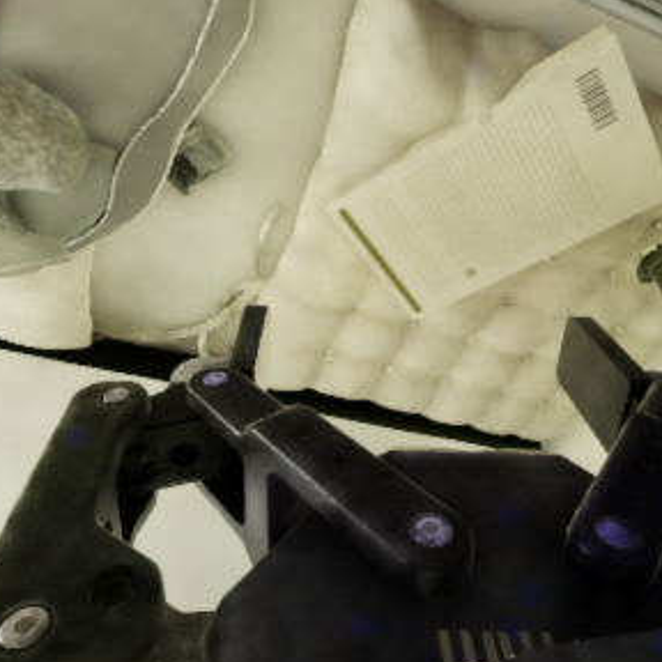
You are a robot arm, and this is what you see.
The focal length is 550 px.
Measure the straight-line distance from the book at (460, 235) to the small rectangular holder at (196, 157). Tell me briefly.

distance from the book at (460, 235) to the small rectangular holder at (196, 157) is roughly 22.9 cm

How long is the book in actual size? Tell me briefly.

Physically, the book is about 22.4 cm in length.

